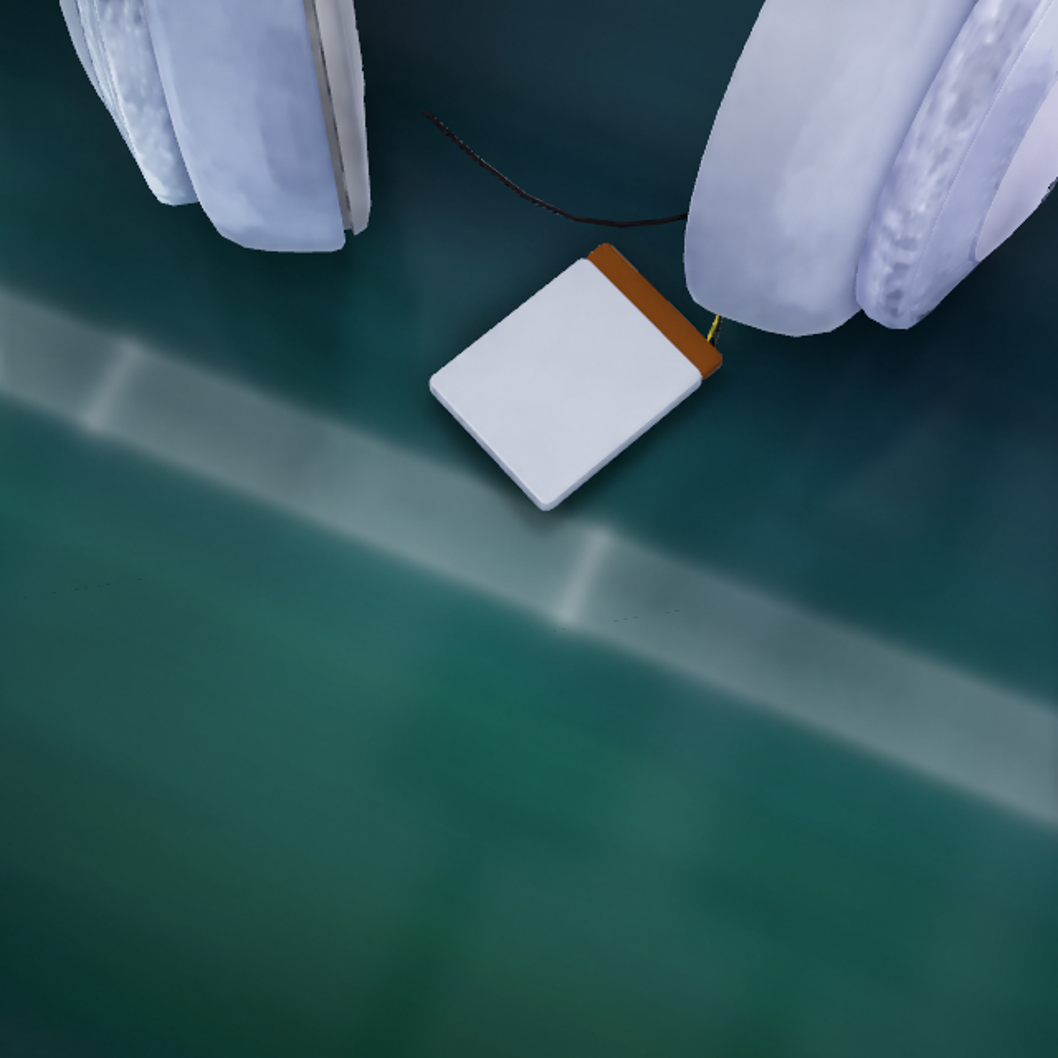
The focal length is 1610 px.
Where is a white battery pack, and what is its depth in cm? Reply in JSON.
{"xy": [609, 381], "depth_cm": 27.6}
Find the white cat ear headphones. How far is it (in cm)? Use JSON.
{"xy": [824, 164], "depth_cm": 21.3}
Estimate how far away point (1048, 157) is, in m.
0.232
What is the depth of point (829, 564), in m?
0.270
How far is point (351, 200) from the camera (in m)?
0.242
